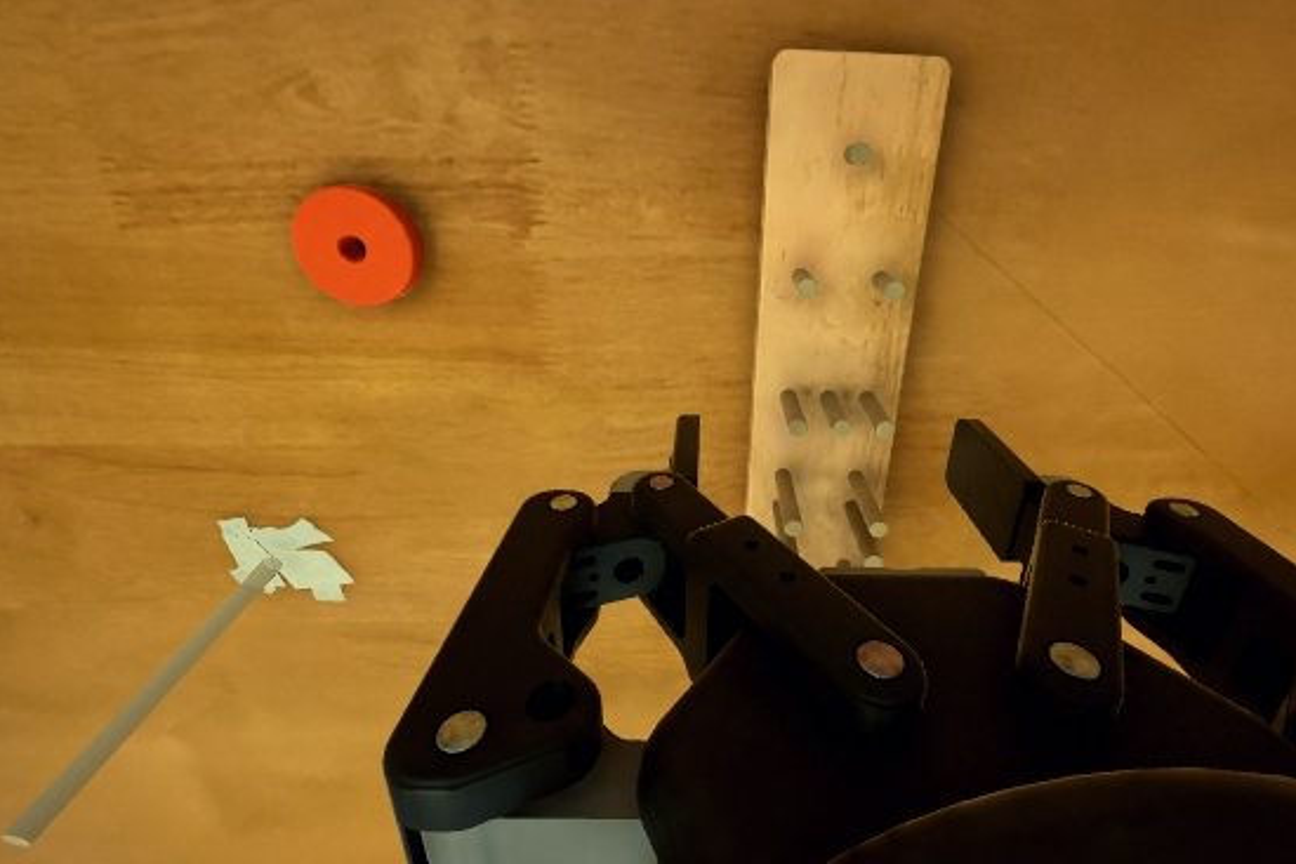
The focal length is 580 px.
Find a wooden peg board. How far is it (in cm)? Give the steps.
Pixel: (818, 189)
Edge pixels: (756, 296), (911, 317)
Apparent size = √((911 - 756)² + (317 - 296)²) = 156 px
Actual size ≈ 5.3 cm
Distance from the camera = focal length · actual size / apparent size = 580 · 5.3 / 156 = 19.7 cm
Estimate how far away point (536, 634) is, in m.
0.081
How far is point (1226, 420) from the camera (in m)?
0.229
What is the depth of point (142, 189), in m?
0.185
